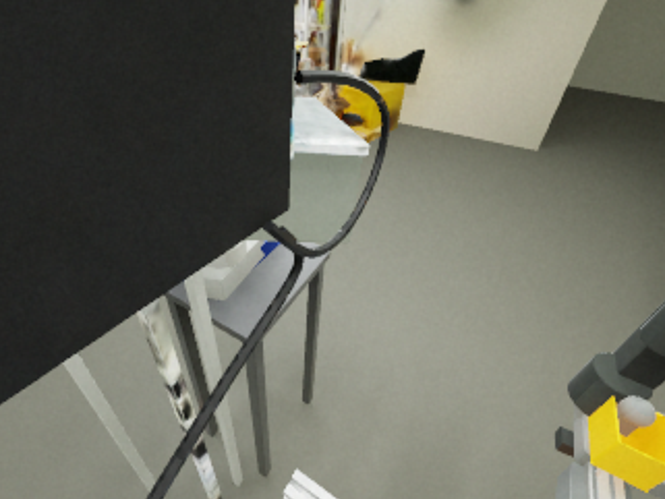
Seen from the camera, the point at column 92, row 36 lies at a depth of 6 cm.
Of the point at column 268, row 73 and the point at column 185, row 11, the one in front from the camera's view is the point at column 185, row 11.
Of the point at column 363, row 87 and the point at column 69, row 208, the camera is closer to the point at column 69, row 208.
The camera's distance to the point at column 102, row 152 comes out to 7 cm.
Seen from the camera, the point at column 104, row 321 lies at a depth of 9 cm.
